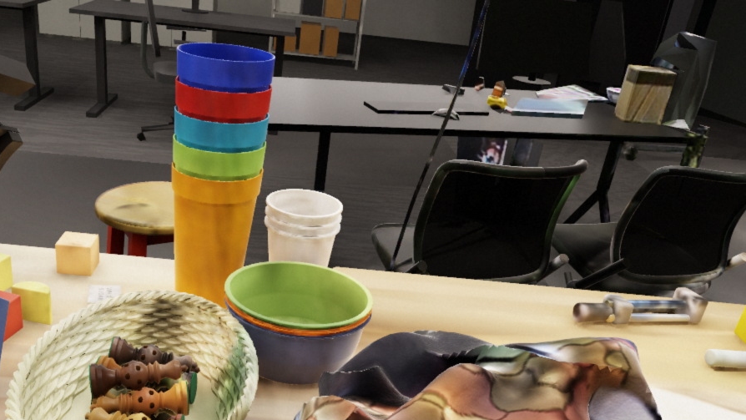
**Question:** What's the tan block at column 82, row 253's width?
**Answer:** approx. 0.050 m

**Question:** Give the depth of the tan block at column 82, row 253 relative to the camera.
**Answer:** approx. 0.730 m

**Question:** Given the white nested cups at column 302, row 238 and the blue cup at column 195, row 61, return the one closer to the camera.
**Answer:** the blue cup

